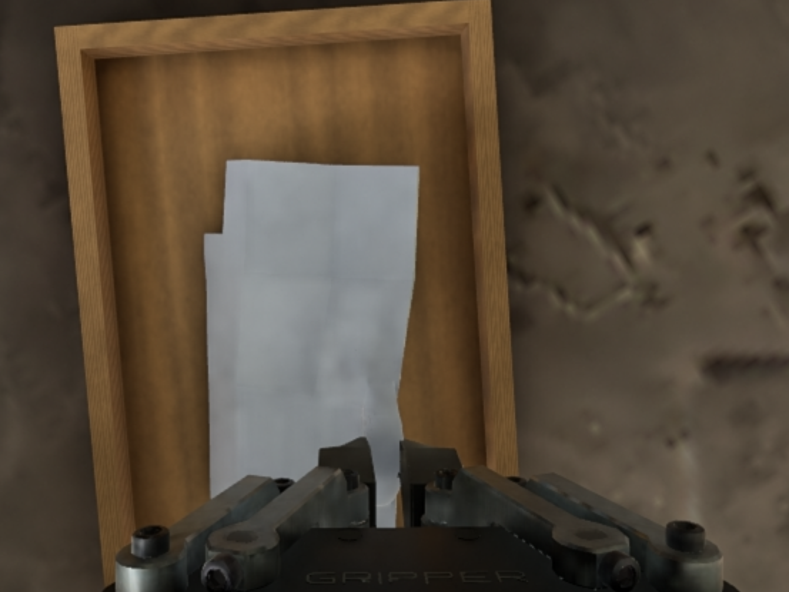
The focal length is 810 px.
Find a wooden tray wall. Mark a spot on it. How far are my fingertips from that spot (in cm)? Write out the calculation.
Where the fingertips would meet: pixel (380, 444), depth ≈ 23.2 cm
Wooden tray wall: pixel (444, 22), depth ≈ 27.9 cm
Forward = object depth − fingertip depth = 27.9 − 23.2 = 4.7 cm
Right of the fingertips ≈ 2.4 cm
Down from the fingertips ≈ -13.6 cm
Distance = √(forward² + right² + down²) = √(4.7² + 2.4² + (-13.6)²) = 14.6 cm
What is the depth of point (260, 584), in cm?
11.6
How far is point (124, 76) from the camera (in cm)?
29.4
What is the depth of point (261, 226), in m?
0.27
